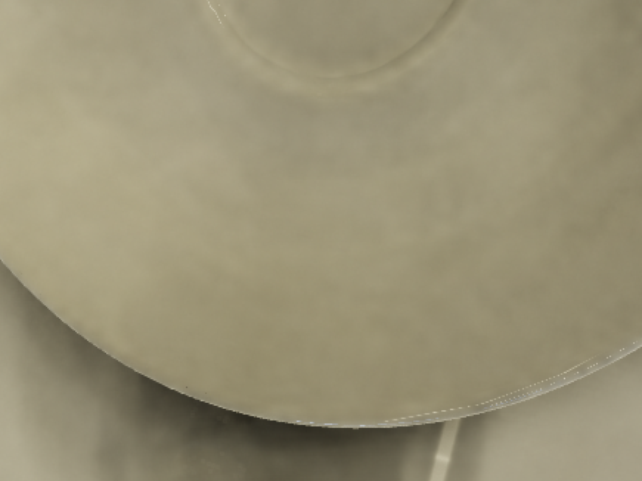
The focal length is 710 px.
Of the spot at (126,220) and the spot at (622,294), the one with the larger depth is the spot at (126,220).
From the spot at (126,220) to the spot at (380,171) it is 3.7 cm.
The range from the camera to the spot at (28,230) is 9.8 cm.
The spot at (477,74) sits 9.1 cm from the camera.
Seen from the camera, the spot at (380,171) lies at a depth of 9.6 cm.
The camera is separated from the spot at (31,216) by 9.9 cm.
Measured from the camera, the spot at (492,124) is 9.2 cm away.
